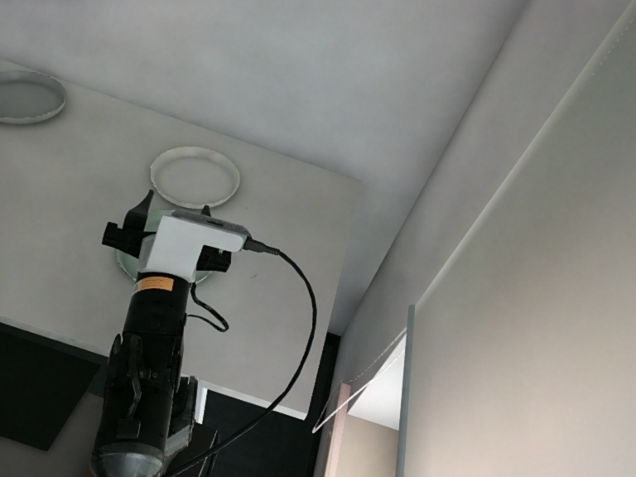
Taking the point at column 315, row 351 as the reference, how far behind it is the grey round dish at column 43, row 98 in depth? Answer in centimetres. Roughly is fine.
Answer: 25 centimeters
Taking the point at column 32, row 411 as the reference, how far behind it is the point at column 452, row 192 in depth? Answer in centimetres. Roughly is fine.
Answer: 20 centimeters
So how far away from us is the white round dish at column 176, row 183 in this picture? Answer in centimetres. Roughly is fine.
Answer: 96 centimeters
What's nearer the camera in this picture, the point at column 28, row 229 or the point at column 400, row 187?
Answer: the point at column 28, row 229
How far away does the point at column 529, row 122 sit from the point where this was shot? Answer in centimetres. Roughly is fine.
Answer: 60 centimeters
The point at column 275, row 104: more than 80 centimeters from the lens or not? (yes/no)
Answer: yes
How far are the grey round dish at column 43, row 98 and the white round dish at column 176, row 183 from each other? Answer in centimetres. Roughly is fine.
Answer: 39 centimeters
